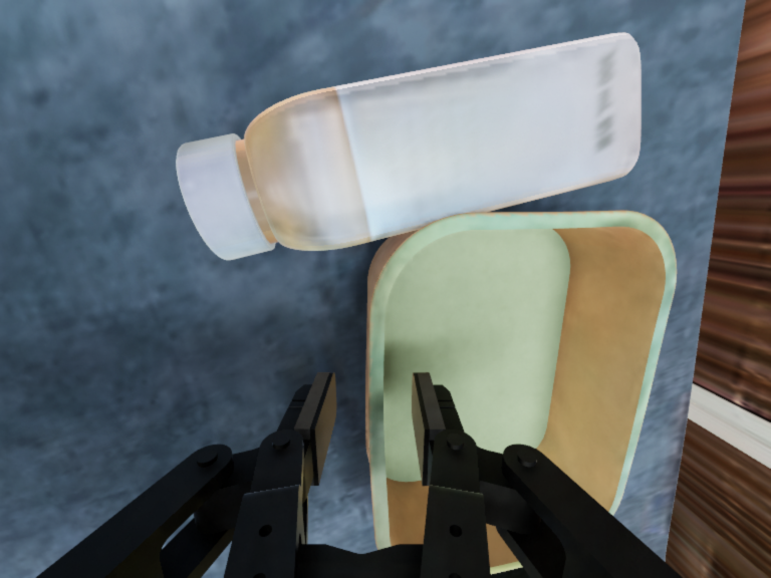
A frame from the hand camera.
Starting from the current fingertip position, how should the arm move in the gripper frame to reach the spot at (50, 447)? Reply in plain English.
Travel 0.152 meters left, 0.033 meters down and 0.011 meters forward.

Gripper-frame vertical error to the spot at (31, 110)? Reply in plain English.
The gripper's vertical error to the spot at (31, 110), expressed in its own frame, is 0.110 meters up.

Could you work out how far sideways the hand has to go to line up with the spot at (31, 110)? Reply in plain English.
Best guess: 0.124 meters left.

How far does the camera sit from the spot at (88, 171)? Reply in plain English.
Close to 0.129 meters.

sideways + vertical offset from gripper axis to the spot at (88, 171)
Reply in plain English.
The sideways and vertical offset from the gripper's axis to the spot at (88, 171) is 0.111 meters left and 0.090 meters up.

